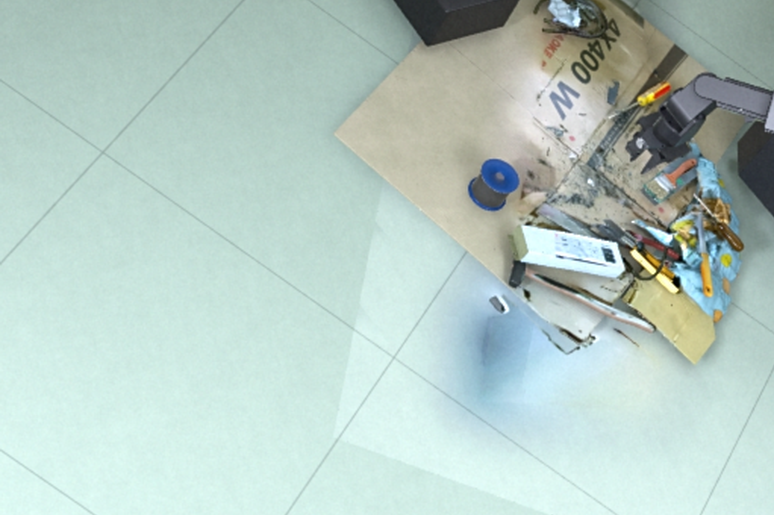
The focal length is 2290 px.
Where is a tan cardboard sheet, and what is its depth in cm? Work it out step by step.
Pixel: (659, 312)
Edge pixels: (633, 279), (710, 346)
Apparent size = √((710 − 633)² + (346 − 279)²) = 102 px
Real size ≈ 18.9 cm
Distance = focal length × real size ÷ apparent size = 2290 × 18.9 ÷ 102 = 424.3 cm
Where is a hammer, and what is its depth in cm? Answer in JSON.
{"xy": [608, 311], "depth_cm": 415.4}
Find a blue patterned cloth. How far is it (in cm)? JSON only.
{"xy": [718, 203], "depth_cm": 442.0}
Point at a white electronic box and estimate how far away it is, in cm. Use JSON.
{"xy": [565, 244], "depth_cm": 416.1}
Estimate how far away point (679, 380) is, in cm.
418.2
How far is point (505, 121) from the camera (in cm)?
433.9
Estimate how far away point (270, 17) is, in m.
4.222
